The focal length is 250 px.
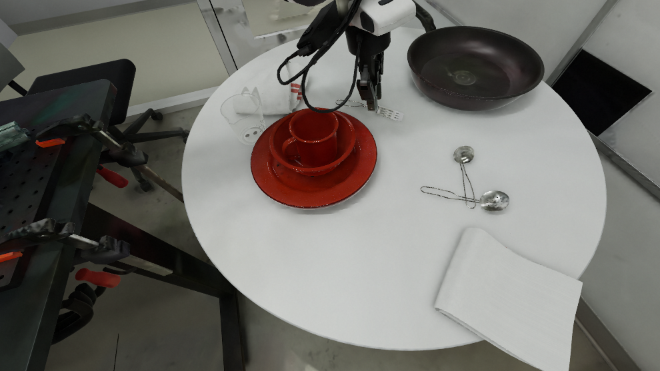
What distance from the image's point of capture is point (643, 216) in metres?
0.690

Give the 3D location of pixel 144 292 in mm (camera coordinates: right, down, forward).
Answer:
(-839, 484, 1121)

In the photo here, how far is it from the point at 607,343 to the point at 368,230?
1.130 m

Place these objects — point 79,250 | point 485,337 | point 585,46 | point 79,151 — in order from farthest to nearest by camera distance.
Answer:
point 585,46 > point 79,151 > point 79,250 > point 485,337

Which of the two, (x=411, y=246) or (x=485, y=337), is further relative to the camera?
(x=411, y=246)

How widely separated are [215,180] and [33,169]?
263 mm

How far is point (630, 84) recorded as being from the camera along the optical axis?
630 millimetres

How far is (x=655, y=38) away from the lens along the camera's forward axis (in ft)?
1.872

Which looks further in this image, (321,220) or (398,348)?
(321,220)

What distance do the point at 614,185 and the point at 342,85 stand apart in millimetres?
860

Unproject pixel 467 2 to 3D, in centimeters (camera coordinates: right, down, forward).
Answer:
(58.0, -77.7, 104.1)

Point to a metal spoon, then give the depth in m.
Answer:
(504,198), 0.442 m

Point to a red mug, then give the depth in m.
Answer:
[304,120], 0.491 m

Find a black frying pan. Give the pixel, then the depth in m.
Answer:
(477, 84), 0.635 m

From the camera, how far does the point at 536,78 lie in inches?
22.20

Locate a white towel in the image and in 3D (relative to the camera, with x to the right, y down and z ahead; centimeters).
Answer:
[483, 275], at (22.9, 13.4, 36.9)

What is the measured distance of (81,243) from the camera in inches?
13.60

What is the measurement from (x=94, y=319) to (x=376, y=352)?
1.206 meters

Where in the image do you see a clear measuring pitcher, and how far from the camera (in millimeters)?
(251, 118), 505 millimeters

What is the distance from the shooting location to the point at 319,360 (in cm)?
94.9

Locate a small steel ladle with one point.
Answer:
(461, 156)

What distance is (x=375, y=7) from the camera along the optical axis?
337 millimetres

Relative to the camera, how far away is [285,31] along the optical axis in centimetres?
159.7
